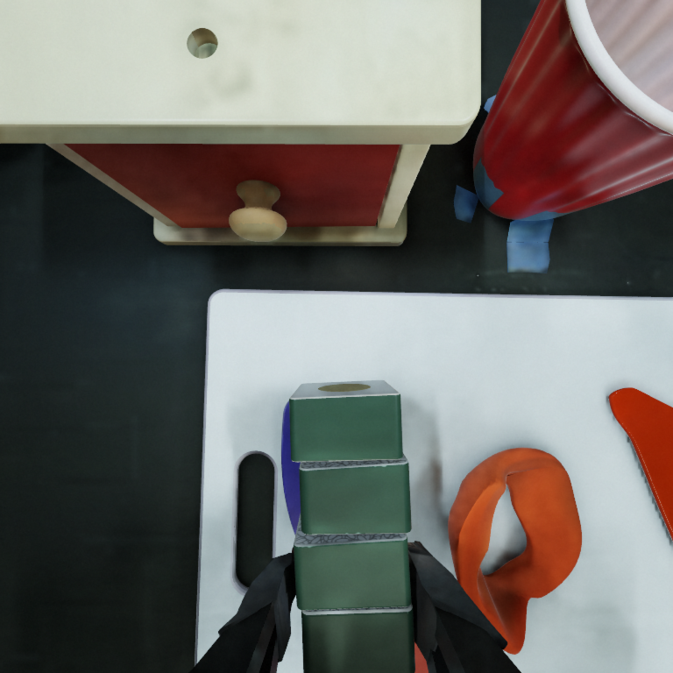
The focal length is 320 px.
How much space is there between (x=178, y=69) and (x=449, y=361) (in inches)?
6.83

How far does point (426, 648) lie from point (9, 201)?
1.021ft

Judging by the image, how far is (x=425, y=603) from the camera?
9.8cm

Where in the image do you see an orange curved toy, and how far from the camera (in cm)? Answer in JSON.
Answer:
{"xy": [545, 477], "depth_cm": 17.5}

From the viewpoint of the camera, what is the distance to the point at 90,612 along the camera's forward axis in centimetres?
19.2

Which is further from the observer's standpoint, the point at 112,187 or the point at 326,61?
the point at 112,187

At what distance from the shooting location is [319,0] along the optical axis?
0.087m

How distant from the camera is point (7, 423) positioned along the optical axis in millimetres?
196

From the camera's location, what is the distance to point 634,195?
0.195 meters

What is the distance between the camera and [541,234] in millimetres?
192

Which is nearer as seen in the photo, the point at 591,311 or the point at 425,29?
the point at 425,29

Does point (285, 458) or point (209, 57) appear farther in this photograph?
point (285, 458)

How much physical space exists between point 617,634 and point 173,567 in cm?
26.3

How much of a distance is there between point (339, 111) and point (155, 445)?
0.659ft

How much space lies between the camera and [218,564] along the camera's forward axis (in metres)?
0.187

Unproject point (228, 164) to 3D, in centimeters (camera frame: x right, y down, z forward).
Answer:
(-4.1, -6.5, 12.0)

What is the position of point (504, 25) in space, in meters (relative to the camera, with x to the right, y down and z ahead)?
(0.105, -0.194, 0.198)

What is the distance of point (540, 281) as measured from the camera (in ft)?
0.638
